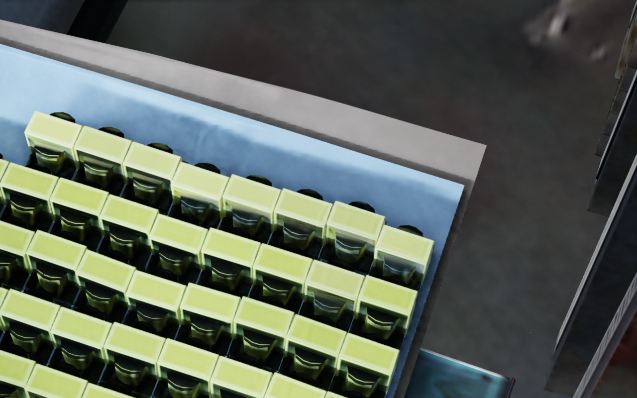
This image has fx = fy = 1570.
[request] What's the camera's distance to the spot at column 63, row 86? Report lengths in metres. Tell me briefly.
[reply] The camera is separated from the spot at column 63, row 86 by 0.632 metres.
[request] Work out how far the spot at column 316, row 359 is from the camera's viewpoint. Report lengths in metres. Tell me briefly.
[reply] The spot at column 316, row 359 appears at a camera distance of 0.565 metres.
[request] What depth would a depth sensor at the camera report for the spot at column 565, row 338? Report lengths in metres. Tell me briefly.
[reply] The spot at column 565, row 338 is at a depth of 1.095 metres.
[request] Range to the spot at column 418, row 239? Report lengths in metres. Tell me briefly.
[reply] The spot at column 418, row 239 appears at a camera distance of 0.583 metres.
